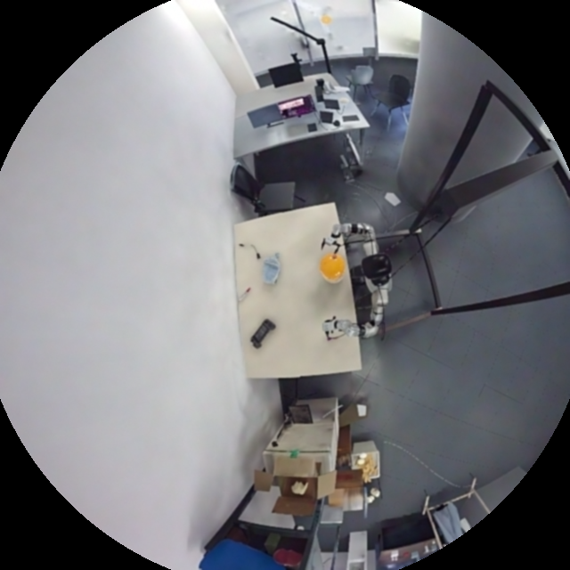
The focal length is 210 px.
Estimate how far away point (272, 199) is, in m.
2.013
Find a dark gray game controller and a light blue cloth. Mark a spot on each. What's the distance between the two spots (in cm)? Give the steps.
Dark gray game controller: pixel (265, 324), depth ≈ 142.3 cm
Light blue cloth: pixel (270, 271), depth ≈ 149.0 cm
Difference in the image plane ≈ 36.9 cm
Depth difference = 149.0 - 142.3 = 6.7 cm
Straight-line distance = √(difference in the image plane² + depth difference²) = √(36.9² + 6.7²) = 37.5 cm
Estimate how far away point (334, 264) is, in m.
1.176
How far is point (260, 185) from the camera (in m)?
2.032
